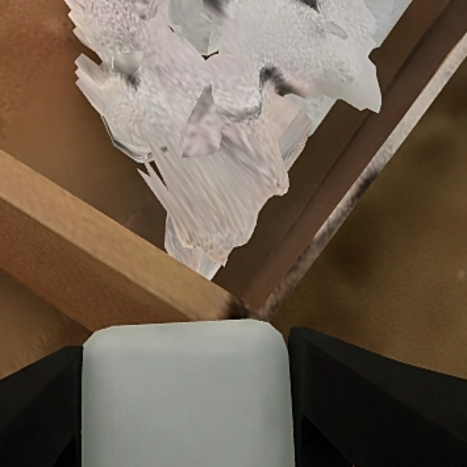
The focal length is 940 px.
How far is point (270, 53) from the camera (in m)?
0.21
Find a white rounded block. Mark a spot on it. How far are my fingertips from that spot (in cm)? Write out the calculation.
Where the fingertips would meet: pixel (185, 376), depth ≈ 13.6 cm
White rounded block: pixel (222, 441), depth ≈ 12.5 cm
Ahead = object depth − fingertip depth = 12.5 − 13.6 = -1.1 cm
Right of the fingertips ≈ 0.5 cm
Down from the fingertips ≈ 0.7 cm
Distance = √(ahead² + right² + down²) = √((-1.1)² + 0.5² + 0.7²) = 1.4 cm
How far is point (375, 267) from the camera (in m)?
0.24
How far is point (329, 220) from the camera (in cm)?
16.8
